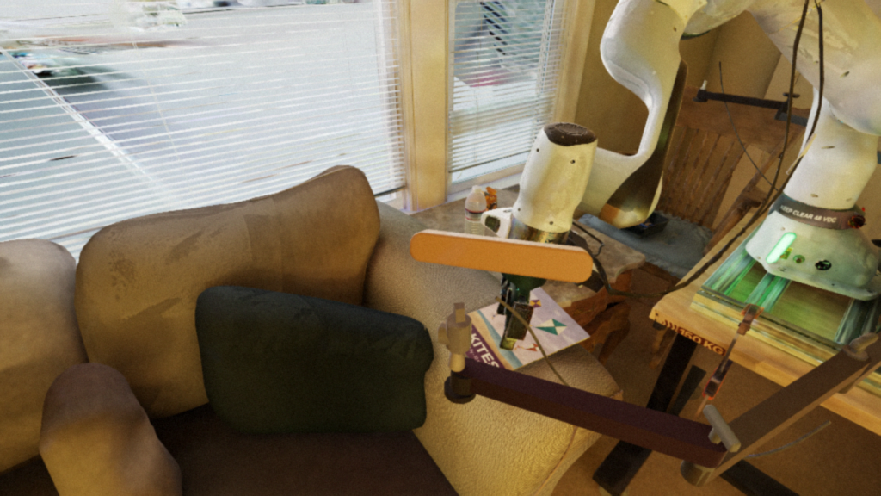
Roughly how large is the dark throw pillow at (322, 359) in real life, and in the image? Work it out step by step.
Actual span: about 43.0 cm
Opposite edges: (201, 359), (432, 359)
Span in pixels = 432 - 201 = 231 px
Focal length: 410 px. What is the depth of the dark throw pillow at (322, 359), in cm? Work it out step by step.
Distance from the camera = focal length * actual span / span in pixels = 410 * 43.0 / 231 = 76.3 cm
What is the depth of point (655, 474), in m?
1.256
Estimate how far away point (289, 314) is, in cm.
73.4
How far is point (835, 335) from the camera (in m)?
0.727
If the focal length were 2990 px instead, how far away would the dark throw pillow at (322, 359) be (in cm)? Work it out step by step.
Distance from the camera = focal length * actual span / span in pixels = 2990 * 43.0 / 231 = 556.6 cm
